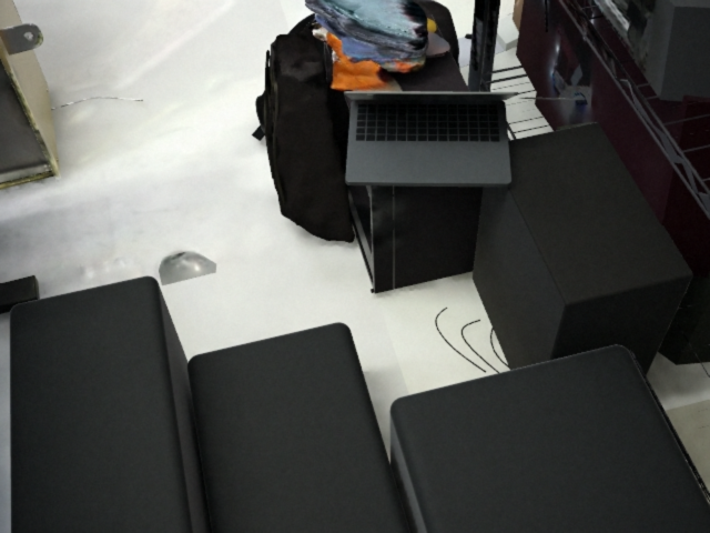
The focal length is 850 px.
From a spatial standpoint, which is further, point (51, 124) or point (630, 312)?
point (51, 124)

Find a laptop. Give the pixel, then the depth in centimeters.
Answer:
[398, 134], 164.1 centimeters

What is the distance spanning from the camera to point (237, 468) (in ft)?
4.82

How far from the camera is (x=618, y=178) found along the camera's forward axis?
1572 millimetres

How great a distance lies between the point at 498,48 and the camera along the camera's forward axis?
2471 millimetres

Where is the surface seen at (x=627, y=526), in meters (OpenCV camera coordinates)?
(0.415, 0.397, 1.303)

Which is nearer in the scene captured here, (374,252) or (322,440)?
(322,440)

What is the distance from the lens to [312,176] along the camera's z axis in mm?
1928

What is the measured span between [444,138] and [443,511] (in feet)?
2.28

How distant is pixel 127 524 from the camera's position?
1262 millimetres

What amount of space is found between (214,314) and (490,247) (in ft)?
2.12

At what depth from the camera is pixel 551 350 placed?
5.026 ft

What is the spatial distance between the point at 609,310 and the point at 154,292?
794mm

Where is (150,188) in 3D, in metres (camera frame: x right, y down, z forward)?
(-0.525, -0.201, 2.193)

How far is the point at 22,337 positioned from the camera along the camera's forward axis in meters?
1.47

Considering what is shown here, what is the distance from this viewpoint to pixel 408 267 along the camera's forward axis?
1899 millimetres

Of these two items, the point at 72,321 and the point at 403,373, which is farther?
the point at 403,373

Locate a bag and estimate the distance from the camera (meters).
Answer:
(295, 183), 1.930 meters

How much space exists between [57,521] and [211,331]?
70.4cm
